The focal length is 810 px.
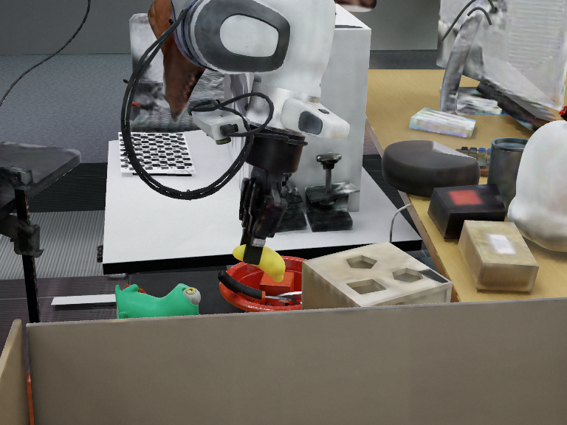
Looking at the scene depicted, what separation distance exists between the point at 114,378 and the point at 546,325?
24.1 centimetres

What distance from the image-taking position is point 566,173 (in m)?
1.305

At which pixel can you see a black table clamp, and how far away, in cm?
[328, 214], 173.2 cm

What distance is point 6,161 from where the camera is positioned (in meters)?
1.265

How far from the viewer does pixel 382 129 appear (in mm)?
1992

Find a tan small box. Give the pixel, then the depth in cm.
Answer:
(487, 259), 122.4 cm

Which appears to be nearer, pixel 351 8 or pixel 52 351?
pixel 52 351

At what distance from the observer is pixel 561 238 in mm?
1313

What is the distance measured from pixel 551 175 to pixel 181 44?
652 mm

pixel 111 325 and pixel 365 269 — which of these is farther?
pixel 365 269

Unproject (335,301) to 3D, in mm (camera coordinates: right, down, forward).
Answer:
(65, 111, 1002)

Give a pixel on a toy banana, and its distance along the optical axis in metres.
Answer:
(271, 263), 1.055 metres

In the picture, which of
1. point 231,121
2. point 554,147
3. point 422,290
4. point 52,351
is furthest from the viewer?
point 554,147

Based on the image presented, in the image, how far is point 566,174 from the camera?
1.305 metres

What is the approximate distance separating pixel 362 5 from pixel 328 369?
5.371 feet

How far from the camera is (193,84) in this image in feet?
6.101

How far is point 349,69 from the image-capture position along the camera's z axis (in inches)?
65.66

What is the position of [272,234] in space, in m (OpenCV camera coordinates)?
(-0.014, 0.027, 1.009)

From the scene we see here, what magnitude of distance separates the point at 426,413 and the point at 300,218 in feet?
4.079

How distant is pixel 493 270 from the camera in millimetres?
1217
